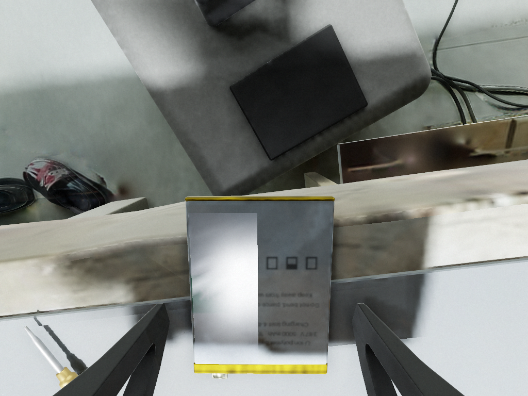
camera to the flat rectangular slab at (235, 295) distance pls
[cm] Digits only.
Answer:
11.7
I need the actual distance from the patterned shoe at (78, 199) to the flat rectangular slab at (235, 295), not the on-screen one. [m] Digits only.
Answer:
0.731
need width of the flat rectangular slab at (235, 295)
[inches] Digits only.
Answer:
1.2
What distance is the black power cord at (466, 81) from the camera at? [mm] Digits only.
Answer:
612
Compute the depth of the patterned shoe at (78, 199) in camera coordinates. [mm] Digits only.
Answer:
670
